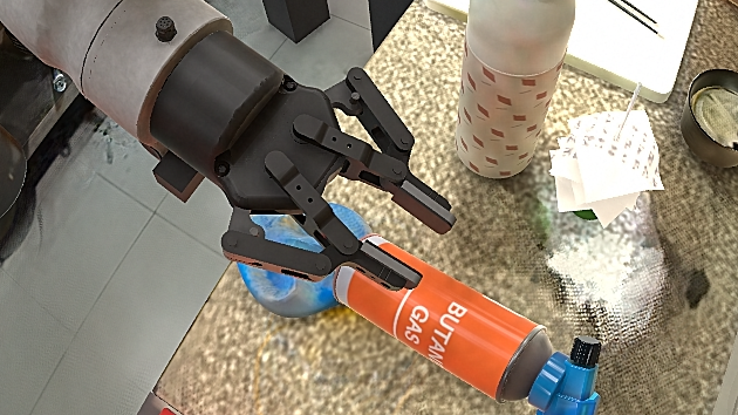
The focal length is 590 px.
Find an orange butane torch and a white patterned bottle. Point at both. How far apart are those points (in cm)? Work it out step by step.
Orange butane torch: pixel (490, 355), depth ≈ 39.0 cm
White patterned bottle: pixel (514, 99), depth ≈ 43.9 cm
Difference across the image ≈ 18.2 cm
Depth difference = 43.9 - 39.0 = 4.9 cm
Total distance = sqrt(difference across the image^2 + depth difference^2) = sqrt(18.2^2 + 4.9^2) = 18.8 cm
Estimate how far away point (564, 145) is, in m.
0.491
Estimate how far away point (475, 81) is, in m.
0.443
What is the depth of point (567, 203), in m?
0.506
